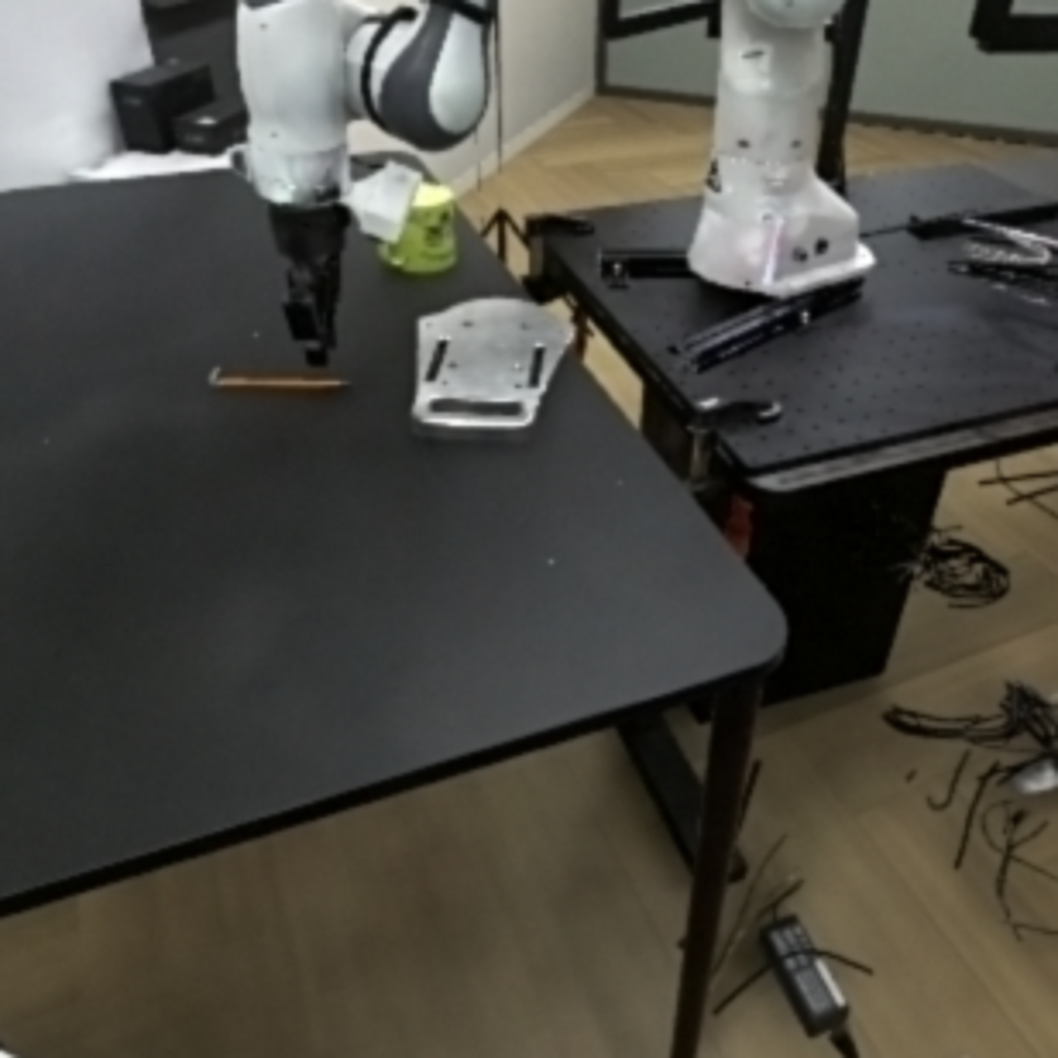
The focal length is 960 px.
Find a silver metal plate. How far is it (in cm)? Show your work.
Position in the image: (479, 352)
Edges: (419, 366), (559, 373)
Size in the image = √((559 - 419)² + (373 - 366)²) = 140 px
Physical size ≈ 15.5 cm
Distance = focal length × physical size / size in the image = 960 × 15.5 / 140 = 106.3 cm
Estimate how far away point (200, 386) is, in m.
1.056
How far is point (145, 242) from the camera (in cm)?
137.3
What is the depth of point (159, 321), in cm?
117.8
